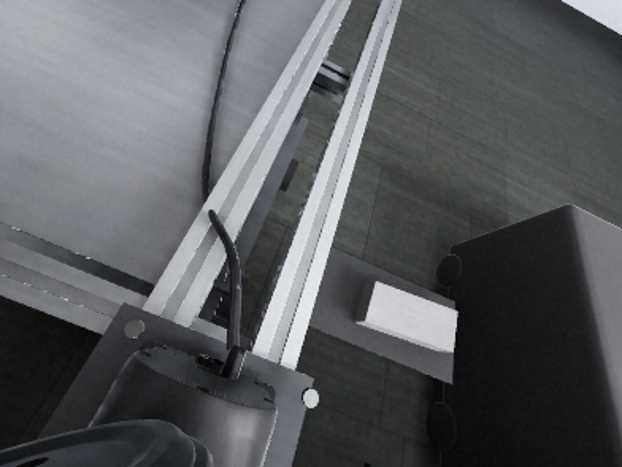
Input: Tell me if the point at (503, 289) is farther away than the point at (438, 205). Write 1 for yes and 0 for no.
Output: 0
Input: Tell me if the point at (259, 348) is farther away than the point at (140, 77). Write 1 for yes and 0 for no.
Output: 0
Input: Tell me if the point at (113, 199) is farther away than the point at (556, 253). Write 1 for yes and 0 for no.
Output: 0
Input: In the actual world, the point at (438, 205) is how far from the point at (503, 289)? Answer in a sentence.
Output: The actual distance between the point at (438, 205) and the point at (503, 289) is close to 53.8 cm.
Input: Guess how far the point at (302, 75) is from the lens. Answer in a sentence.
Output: From the viewpoint of this photo, the point at (302, 75) is 27.8 cm away.
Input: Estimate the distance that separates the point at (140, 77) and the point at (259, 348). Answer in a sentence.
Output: Taking depth into account, the point at (140, 77) and the point at (259, 348) are 26.9 cm apart.
